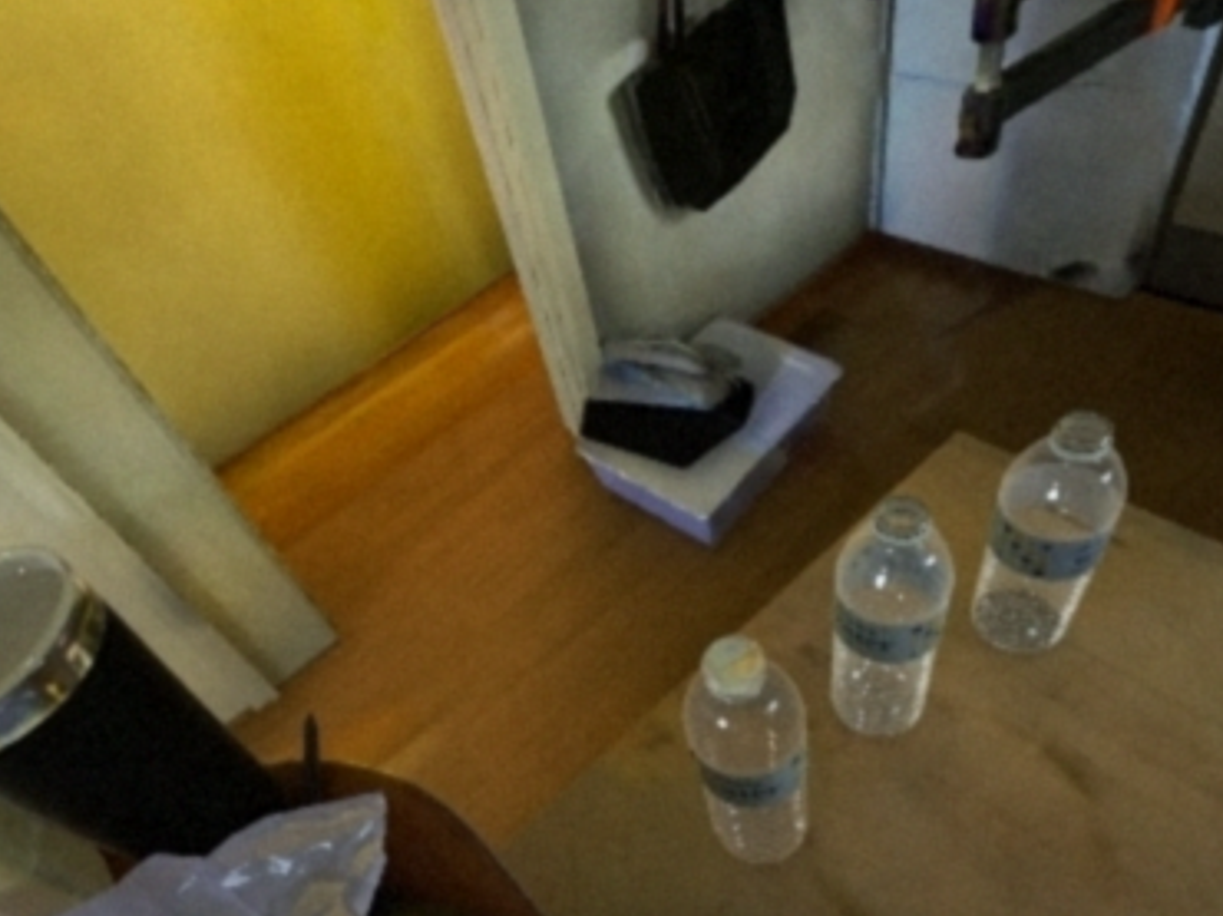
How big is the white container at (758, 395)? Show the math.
True size ≈ 51.1 cm
Opposite edges: (600, 367), (789, 462)
Size in the image = √((789 - 600)² + (462 - 367)²) = 212 px
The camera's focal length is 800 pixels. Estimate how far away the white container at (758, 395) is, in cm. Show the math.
Distance from the camera = focal length × true size / size in the image = 800 × 51.1 / 212 = 192.8 cm
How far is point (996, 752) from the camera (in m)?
0.515
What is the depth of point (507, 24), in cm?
141.1
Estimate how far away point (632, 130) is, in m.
1.712
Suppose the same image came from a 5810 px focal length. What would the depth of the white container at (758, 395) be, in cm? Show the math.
Distance from the camera = focal length × true size / size in the image = 5810 × 51.1 / 212 = 1400.4 cm
